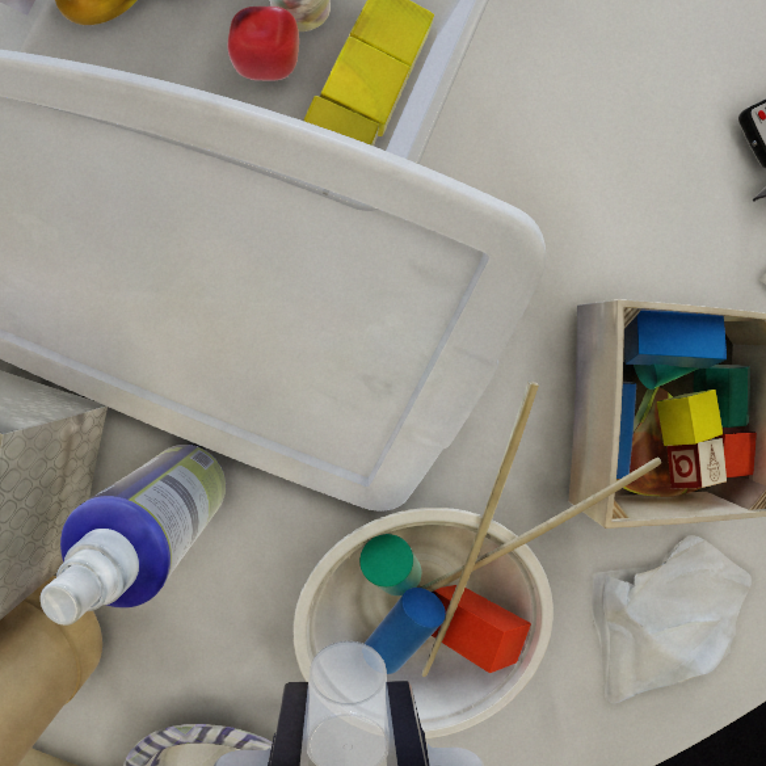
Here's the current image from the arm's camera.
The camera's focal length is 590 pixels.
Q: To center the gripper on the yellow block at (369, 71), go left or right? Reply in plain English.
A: Right for the yellow block at (369, 71).
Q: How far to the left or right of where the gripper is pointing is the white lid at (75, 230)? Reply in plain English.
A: Looks like 141 mm to the left.
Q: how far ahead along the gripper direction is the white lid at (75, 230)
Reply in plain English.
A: About 152 mm, forward only.
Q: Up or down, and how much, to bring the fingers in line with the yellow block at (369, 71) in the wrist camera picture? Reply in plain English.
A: Offset is 262 mm up.
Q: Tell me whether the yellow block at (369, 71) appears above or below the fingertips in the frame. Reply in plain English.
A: The yellow block at (369, 71) appears above the fingertips in the frame.
